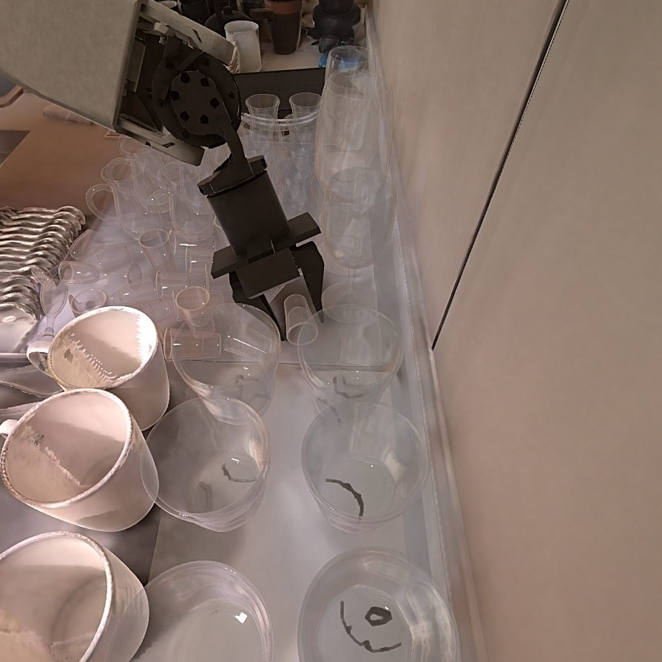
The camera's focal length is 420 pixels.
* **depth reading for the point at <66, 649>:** 11 inches
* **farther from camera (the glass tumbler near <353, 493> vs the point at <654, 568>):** the glass tumbler near <353, 493>
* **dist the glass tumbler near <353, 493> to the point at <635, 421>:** 9 inches
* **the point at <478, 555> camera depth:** 11 inches
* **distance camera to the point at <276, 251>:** 14 inches
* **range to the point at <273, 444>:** 15 inches
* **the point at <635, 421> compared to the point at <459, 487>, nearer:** the point at <635, 421>
